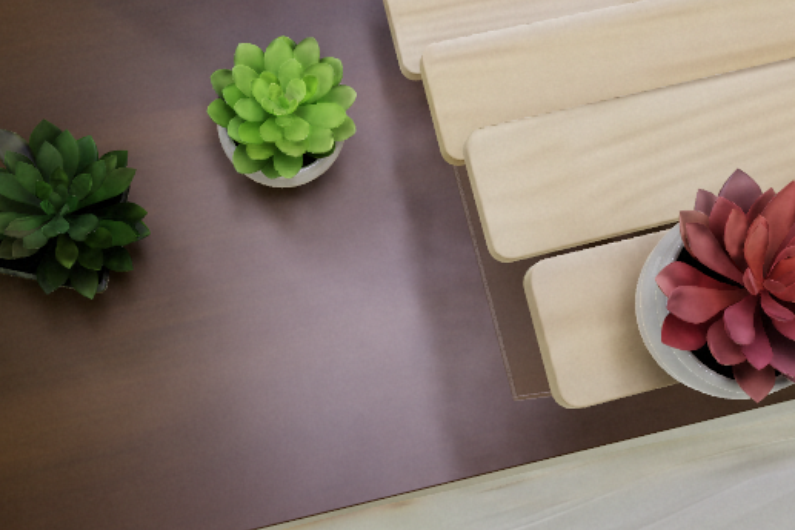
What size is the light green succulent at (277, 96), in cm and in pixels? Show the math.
Physical size: about 6.9 cm
Endpoints: (251, 44), (317, 176)
Size in the image = sqrt((317 - 251)^2 + (176 - 44)^2) = 148 px
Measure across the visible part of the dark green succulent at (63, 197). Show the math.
Physical size: about 7.2 cm
Endpoints: (30, 279), (89, 135)
Size in the image = sqrt((89 - 30)^2 + (279 - 135)^2) = 156 px
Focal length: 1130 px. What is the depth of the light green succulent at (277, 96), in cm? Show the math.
Distance = focal length * physical size / size in the image = 1130 * 6.9 / 148 = 52.7 cm
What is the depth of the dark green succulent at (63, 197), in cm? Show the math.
Distance = focal length * physical size / size in the image = 1130 * 7.2 / 156 = 52.2 cm
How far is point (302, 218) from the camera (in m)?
0.58
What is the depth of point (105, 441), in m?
0.55
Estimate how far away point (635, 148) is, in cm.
45.1
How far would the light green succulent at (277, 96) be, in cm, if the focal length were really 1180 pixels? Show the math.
Distance = focal length * physical size / size in the image = 1180 * 6.9 / 148 = 55.0 cm
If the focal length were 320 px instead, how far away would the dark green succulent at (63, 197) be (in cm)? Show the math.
Distance = focal length * physical size / size in the image = 320 * 7.2 / 156 = 14.8 cm
